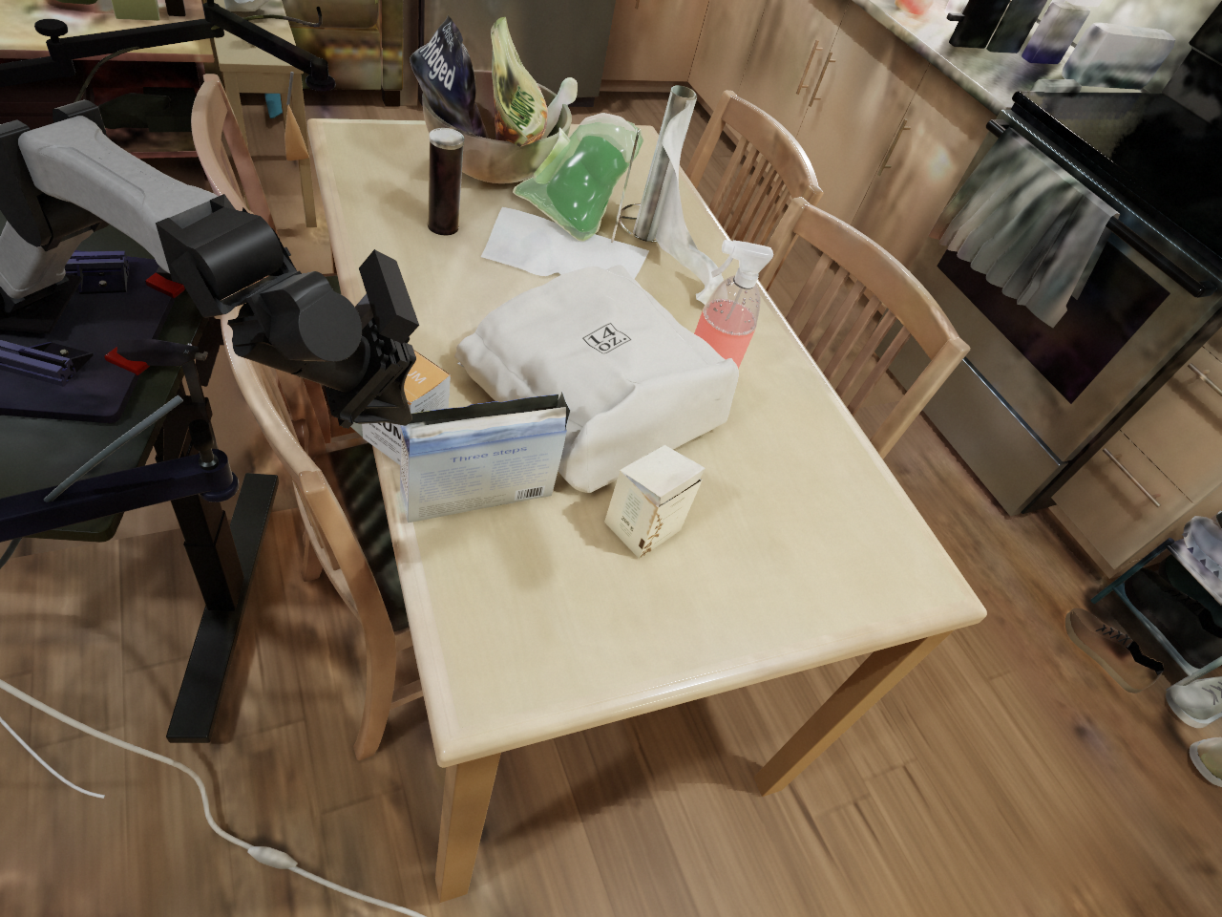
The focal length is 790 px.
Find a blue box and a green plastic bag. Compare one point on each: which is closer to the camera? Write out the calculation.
Blue box: at (439, 455), depth: about 91.1 cm
Green plastic bag: at (577, 203), depth: about 142.2 cm
Compare the depths: 91.1 < 142.2
Closer to the camera: blue box
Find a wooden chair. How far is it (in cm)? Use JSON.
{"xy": [791, 156], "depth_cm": 164.0}
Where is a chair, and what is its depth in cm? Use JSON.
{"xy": [211, 98], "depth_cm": 134.0}
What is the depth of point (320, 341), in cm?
63.1
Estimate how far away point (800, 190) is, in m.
1.594
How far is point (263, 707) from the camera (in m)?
1.541
